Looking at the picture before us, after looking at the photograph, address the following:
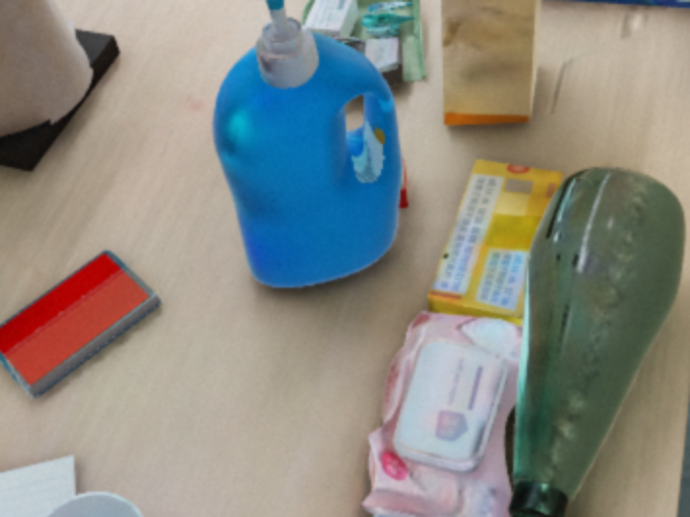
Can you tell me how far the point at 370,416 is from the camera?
759mm

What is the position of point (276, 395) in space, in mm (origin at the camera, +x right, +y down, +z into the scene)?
(-50, 101, 780)

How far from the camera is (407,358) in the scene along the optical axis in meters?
0.75

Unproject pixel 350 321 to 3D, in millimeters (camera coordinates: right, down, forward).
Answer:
(4, 49, 813)

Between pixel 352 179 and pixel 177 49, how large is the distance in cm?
36.9

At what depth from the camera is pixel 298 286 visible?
2.743 ft

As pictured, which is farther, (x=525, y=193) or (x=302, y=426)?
(x=525, y=193)

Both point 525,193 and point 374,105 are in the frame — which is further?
point 525,193

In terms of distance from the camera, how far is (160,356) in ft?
2.68

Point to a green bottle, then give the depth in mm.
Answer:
(605, 315), 688 mm

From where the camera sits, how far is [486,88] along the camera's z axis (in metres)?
0.90

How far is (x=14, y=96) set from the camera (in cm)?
94.5

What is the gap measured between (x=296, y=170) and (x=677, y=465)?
1.059ft

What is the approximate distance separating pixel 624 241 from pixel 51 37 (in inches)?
21.66

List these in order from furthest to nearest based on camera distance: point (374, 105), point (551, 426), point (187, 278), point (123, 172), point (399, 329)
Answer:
point (123, 172) → point (187, 278) → point (399, 329) → point (374, 105) → point (551, 426)

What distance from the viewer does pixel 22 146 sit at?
3.126ft

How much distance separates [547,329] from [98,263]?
38.3 cm

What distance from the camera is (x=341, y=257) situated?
0.81 meters

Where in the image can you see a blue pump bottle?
(300, 175)
